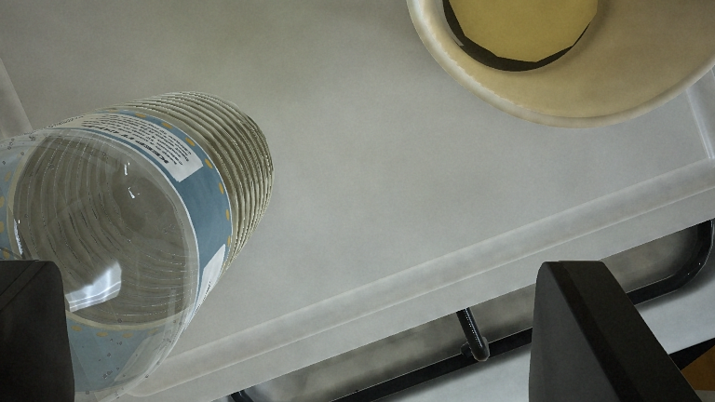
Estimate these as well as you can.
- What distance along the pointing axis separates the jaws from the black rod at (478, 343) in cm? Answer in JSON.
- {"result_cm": 22.4}
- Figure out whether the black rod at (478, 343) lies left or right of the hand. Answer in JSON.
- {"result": "right"}
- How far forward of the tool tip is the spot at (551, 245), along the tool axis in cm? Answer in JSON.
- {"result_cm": 21.6}
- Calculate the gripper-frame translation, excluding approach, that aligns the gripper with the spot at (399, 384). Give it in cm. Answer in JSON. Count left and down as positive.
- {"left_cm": -2.6, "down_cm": 15.5}
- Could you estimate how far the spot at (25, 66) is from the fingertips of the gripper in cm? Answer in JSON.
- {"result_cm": 26.6}
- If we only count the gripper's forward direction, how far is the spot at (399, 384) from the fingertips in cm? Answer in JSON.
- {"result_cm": 24.7}
